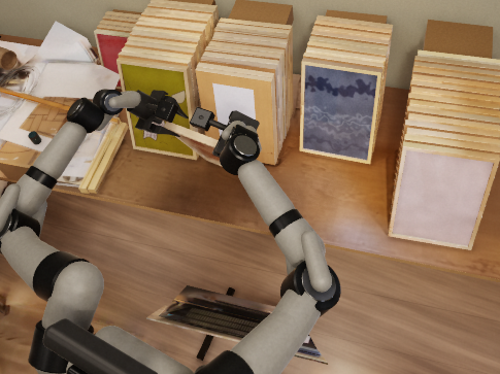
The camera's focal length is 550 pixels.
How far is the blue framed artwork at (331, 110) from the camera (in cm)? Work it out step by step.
True span ~ 20.7 cm
Endpoints: (301, 106), (377, 116)
Span in the image = sqrt((377 - 301)**2 + (116 - 106)**2) = 77 px
Distance from the camera = focal length * true span / span in the image = 550 * 20.7 / 77 = 147.9 cm
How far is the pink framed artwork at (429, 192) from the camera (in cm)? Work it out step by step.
True span ~ 20.7 cm
Endpoints: (396, 187), (486, 202)
Span in the image = sqrt((486 - 396)**2 + (202 - 187)**2) = 91 px
Distance from the camera = focal length * true span / span in the image = 550 * 20.7 / 91 = 125.1 cm
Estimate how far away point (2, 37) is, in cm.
204.4
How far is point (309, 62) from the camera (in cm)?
142.4
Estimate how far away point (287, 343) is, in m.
0.832
